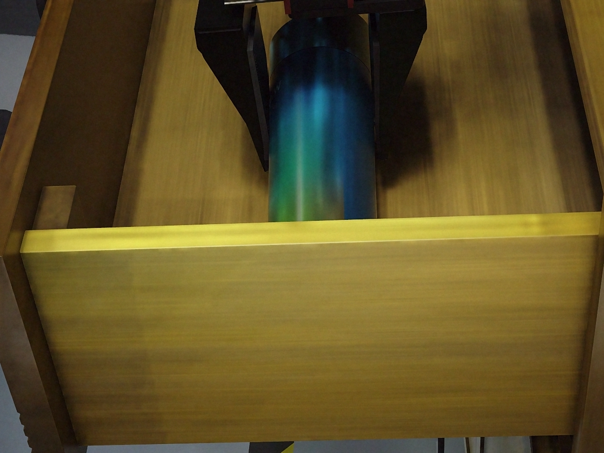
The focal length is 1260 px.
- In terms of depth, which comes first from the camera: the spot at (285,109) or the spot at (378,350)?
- the spot at (378,350)
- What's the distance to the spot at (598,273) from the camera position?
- roughly 44.0 cm
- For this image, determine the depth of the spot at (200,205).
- roughly 62.6 cm
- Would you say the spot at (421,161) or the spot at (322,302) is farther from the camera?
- the spot at (421,161)
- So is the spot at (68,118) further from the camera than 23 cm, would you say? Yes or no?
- yes
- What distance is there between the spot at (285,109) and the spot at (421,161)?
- roughly 8.4 cm
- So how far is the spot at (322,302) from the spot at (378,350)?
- roughly 3.4 cm
